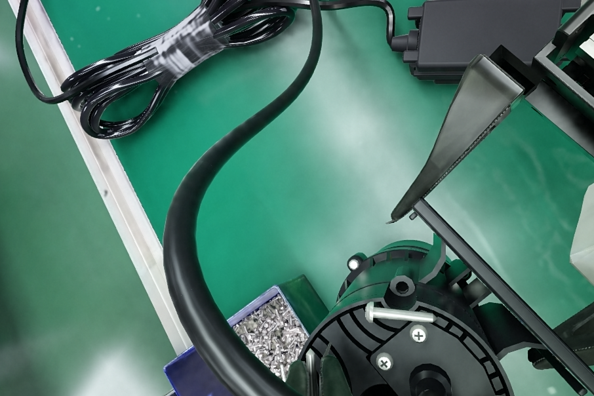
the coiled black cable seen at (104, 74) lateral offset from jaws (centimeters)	left by 17.6
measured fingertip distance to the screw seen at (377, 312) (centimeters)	2.4
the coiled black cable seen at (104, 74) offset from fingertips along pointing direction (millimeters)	257
